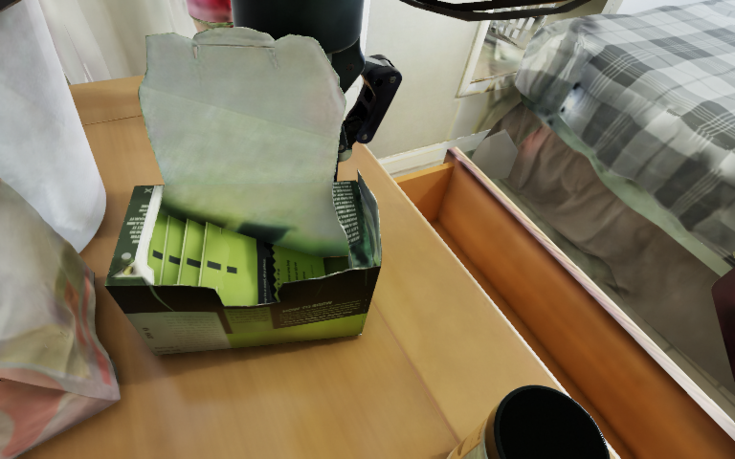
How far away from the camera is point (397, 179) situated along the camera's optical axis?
22.80 inches

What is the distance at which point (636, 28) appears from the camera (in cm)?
138.1

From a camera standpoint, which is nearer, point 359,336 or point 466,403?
point 466,403

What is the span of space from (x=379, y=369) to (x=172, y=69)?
204 millimetres

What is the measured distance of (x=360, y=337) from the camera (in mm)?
275

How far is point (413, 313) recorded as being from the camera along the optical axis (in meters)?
0.292

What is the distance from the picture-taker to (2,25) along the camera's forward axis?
0.634ft

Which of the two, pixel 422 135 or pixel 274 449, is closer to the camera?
pixel 274 449

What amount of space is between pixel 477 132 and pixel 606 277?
0.827 m

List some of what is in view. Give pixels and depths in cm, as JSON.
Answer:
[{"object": "tea box", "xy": [249, 110], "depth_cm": 20.4}, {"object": "boxed tea sachet", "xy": [177, 240], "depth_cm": 24.6}]

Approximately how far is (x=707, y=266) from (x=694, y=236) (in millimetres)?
117

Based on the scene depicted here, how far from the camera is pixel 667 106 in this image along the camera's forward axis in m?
1.103

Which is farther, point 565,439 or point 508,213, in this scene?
point 508,213

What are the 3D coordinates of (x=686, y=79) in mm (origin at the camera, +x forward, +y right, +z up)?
(1160, 912, 428)

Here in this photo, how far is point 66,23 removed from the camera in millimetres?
700

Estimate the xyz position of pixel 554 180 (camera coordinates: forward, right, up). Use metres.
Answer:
(1.546, 0.713, 0.188)

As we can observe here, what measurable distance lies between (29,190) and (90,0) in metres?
0.686

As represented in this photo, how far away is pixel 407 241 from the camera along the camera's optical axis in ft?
1.104
